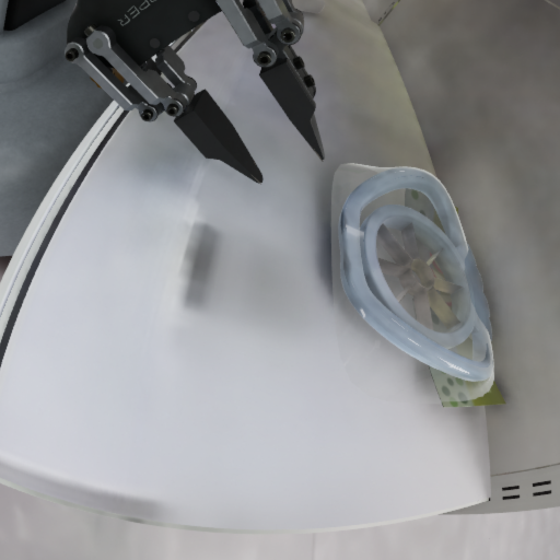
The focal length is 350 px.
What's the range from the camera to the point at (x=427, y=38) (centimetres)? About 44.1cm
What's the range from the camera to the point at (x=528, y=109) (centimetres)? About 24.5cm
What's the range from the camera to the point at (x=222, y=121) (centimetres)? About 15.8cm
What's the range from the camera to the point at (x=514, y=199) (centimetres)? About 25.1cm
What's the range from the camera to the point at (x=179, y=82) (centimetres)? About 13.9cm
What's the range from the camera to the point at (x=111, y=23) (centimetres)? About 9.8cm
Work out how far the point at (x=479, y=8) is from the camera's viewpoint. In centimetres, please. About 32.7cm
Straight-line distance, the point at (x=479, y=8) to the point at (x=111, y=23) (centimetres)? About 50.6cm
